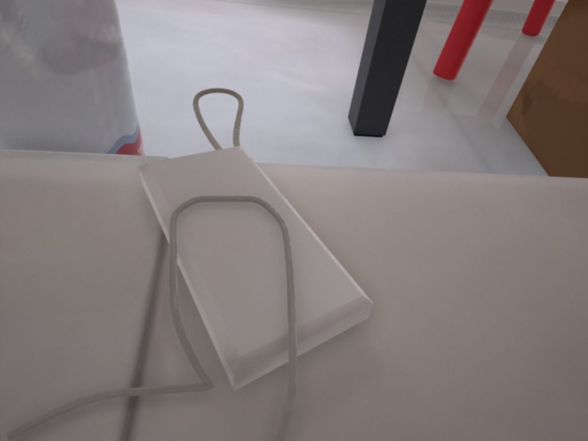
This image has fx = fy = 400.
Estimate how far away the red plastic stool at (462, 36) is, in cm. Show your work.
Actual size ~ 4.3 cm
Edge pixels: (450, 31), (473, 42)
Apparent size = sqrt((473 - 450)**2 + (42 - 31)**2) = 25 px
Depth = focal length * actual size / apparent size = 400 * 4.3 / 25 = 68.8 cm
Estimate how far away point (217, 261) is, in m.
0.17
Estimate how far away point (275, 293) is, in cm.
16.1
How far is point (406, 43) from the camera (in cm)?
45.6
